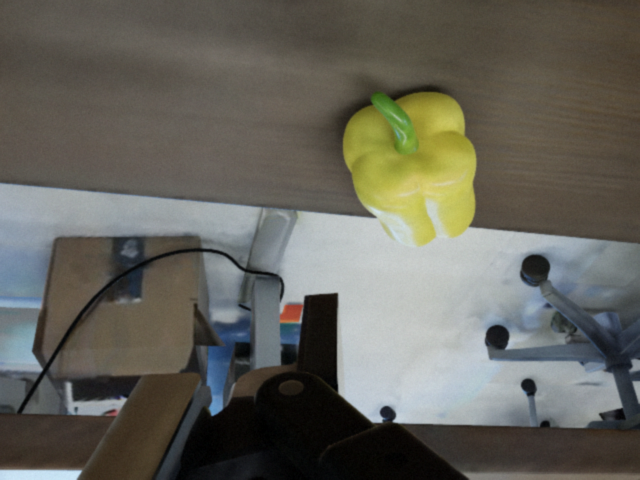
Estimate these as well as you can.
Query: How much distance separates the camera from the office chair at [600, 353]?
A. 191.7cm
B. 122.6cm
Result: A
Query: The point at [233, 389] from the yellow bell pepper at [414, 179], distance?
A. 6.8cm
B. 13.7cm
Result: B
Query: Give me the range from the camera to the point at [182, 164].
A. 65.2cm
B. 29.9cm
Result: B
